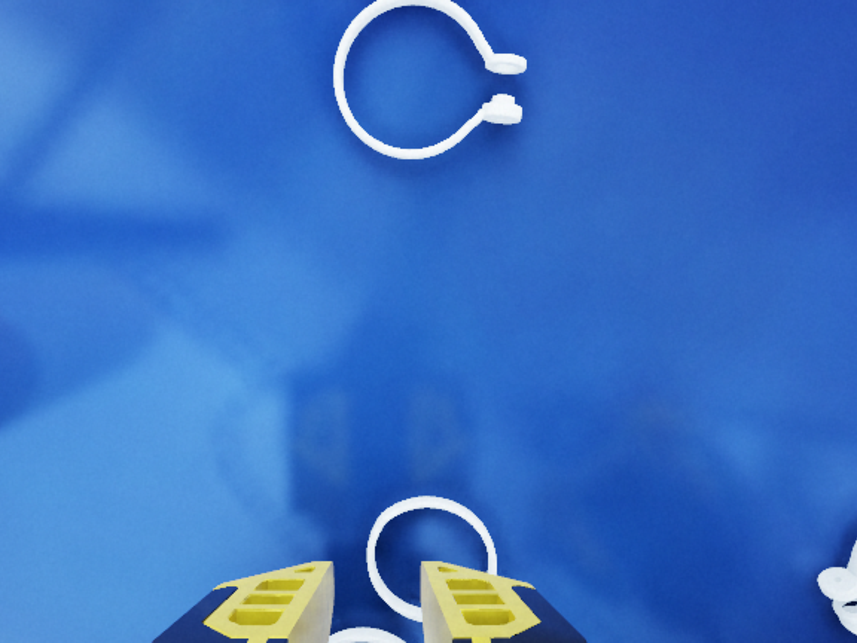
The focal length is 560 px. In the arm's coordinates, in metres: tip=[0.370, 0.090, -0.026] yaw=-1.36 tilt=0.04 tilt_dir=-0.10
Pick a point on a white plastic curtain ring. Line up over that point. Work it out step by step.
White plastic curtain ring: at (506, 61)
Spot straight below the gripper: (377, 535)
Gap right in the picture ≈ 0.036 m
Gap up in the picture ≈ 0.151 m
Picture right, in the arm's axes = (cos(yaw), sin(yaw)) = (cos(-1.36), sin(-1.36)) = (0.209, -0.978)
Picture up, in the arm's axes = (-sin(yaw), cos(yaw)) = (0.978, 0.209)
Move = gap right × picture right + gap up × picture up = 0.036 × (0.209, -0.978) + 0.151 × (0.978, 0.209) = (0.155, -0.004) m
Goal = tip + move = (0.370, 0.090) + (0.155, -0.004) = (0.525, 0.086) m
Distance to move = √(0.155² + (-0.004)²) = 0.155 m
Lined up to begin with (within 0.02 m)? 0.155 ≥ 0.02, so no
